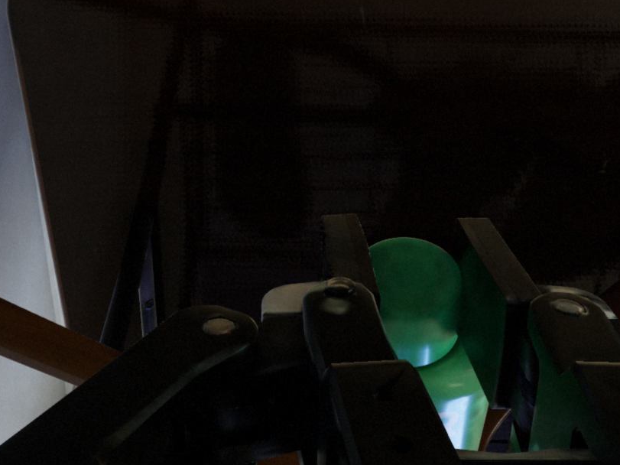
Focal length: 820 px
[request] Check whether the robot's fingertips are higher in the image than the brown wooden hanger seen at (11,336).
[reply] yes
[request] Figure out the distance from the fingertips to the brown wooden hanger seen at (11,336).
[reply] 9 inches
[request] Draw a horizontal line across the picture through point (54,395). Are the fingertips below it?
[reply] no
